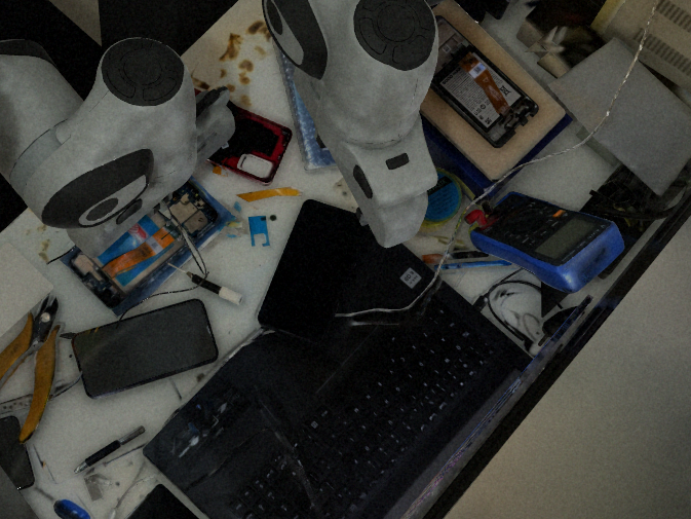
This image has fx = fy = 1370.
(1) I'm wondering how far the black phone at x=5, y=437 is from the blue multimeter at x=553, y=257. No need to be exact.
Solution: 0.6 m
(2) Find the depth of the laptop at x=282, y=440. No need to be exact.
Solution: 1.4 m
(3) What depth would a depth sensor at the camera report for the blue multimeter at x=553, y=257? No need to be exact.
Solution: 1.4 m
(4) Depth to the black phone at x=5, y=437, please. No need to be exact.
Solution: 1.4 m
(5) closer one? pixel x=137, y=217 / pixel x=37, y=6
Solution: Pixel x=137, y=217
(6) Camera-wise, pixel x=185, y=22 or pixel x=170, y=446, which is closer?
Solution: Pixel x=170, y=446
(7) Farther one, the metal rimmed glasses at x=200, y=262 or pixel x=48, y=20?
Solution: Pixel x=48, y=20
